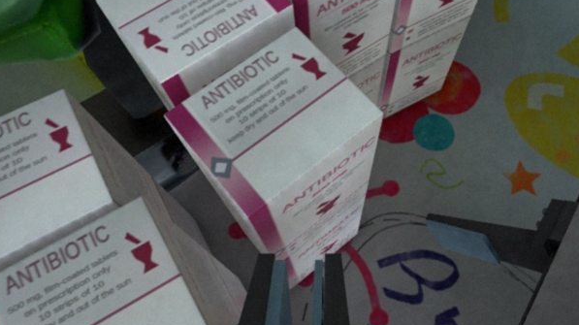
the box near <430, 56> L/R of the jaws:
Right.
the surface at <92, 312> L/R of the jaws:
Left.
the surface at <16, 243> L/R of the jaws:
Left.
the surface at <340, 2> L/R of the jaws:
Right.
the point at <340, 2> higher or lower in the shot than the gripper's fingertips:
Higher.
